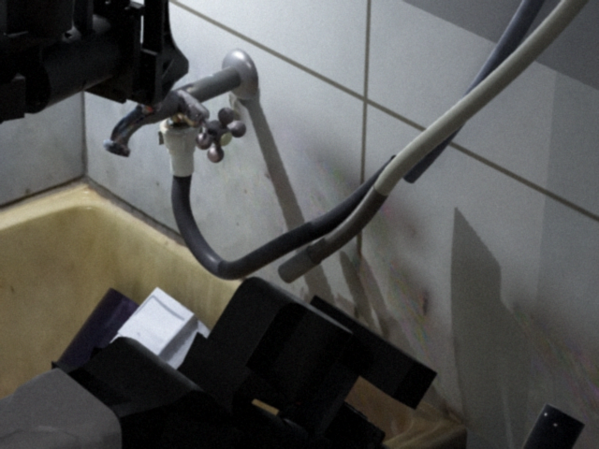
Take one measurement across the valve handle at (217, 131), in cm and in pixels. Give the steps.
Real size ~ 2.6 cm
Edge pixels: (208, 123), (229, 142)
Size in the image = sqrt((229 - 208)**2 + (142 - 123)**2) = 28 px
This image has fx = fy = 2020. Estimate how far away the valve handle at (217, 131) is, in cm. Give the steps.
Distance = focal length * real size / size in the image = 2020 * 2.6 / 28 = 187.6 cm
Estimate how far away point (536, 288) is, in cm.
169.8
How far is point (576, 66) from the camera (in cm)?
158.2
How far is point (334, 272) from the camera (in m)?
1.918
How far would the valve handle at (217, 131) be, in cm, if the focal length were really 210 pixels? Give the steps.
Distance = focal length * real size / size in the image = 210 * 2.6 / 28 = 19.5 cm
